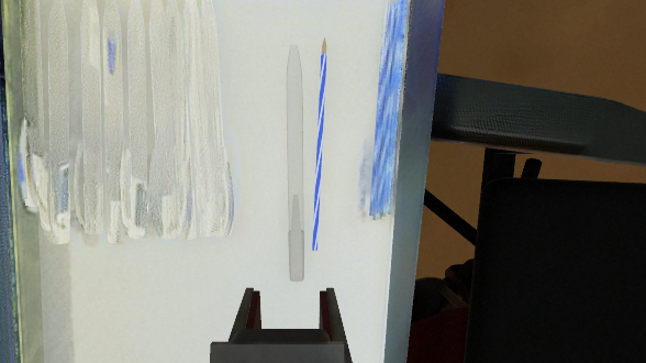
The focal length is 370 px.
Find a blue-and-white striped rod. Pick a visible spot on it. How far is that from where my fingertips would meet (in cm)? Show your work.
Where the fingertips would meet: at (290, 311), depth ≈ 17.2 cm
Blue-and-white striped rod: at (314, 227), depth ≈ 20.8 cm
Forward = object depth − fingertip depth = 20.8 − 17.2 = 3.6 cm
Right of the fingertips ≈ 1.3 cm
Down from the fingertips ≈ -3.7 cm
Distance = √(forward² + right² + down²) = √(3.6² + 1.3² + (-3.7)²) = 5.3 cm
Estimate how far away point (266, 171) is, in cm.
20.8
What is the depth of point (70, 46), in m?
0.200
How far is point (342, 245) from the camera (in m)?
0.213
